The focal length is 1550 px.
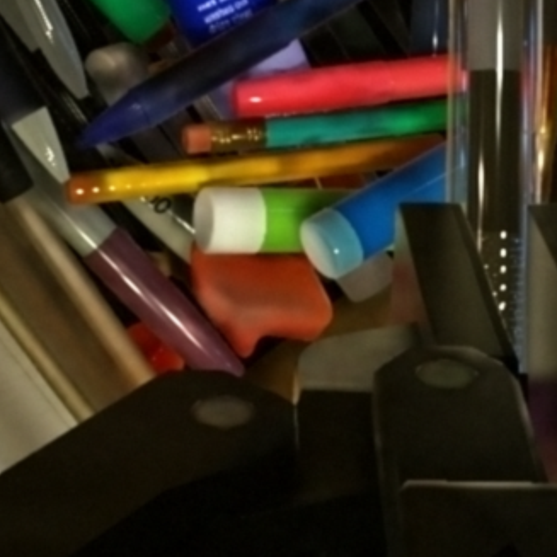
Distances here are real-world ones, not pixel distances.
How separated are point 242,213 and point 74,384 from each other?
5.8 centimetres

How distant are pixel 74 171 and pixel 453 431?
0.271 m

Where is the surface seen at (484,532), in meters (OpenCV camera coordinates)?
(0.013, 0.016, 0.101)

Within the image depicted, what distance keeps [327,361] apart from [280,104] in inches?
9.56

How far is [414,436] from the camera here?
0.388 ft

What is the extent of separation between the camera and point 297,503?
120 mm

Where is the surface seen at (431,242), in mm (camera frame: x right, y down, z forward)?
(15, -4, 157)

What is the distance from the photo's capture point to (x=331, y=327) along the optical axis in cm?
44.0

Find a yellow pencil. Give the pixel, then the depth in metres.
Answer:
[150,179], 0.375 metres

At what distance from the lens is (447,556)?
98 millimetres

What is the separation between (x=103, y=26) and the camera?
42.1cm

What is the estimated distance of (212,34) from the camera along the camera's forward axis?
384mm

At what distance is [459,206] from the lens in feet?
0.546

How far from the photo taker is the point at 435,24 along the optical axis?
400 mm
